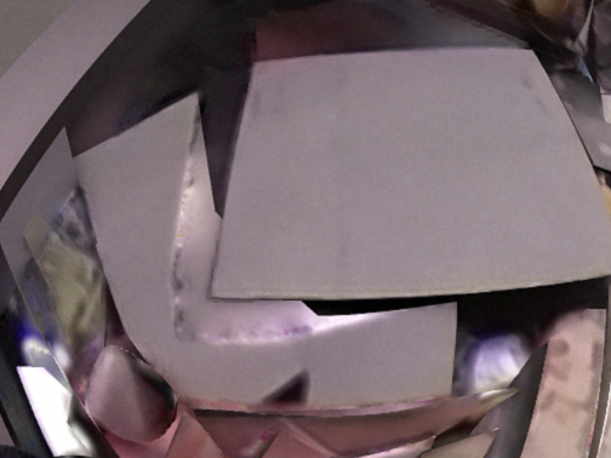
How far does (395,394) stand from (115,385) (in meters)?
0.130

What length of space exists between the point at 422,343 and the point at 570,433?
101mm

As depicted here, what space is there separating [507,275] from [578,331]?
60 mm

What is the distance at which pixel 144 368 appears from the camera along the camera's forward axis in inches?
6.68

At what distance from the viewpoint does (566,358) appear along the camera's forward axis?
17.2cm

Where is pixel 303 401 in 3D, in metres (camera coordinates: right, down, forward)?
(0.000, 0.078, 0.167)

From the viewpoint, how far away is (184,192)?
227mm

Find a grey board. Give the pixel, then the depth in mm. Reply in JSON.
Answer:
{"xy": [370, 148], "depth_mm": 224}

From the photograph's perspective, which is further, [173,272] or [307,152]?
[307,152]

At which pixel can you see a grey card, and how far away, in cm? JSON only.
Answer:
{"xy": [331, 358], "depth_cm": 17.3}

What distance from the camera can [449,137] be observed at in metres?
0.222

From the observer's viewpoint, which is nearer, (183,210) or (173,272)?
(173,272)

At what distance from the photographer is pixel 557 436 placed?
6.09 inches

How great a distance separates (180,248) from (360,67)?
0.175 m

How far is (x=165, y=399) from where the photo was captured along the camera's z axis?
16.0cm

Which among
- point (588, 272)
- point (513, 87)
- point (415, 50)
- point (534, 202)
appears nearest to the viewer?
point (588, 272)

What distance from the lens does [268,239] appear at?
0.201 metres

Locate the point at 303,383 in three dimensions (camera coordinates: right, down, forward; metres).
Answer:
(0.000, 0.071, 0.170)

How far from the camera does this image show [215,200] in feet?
0.730
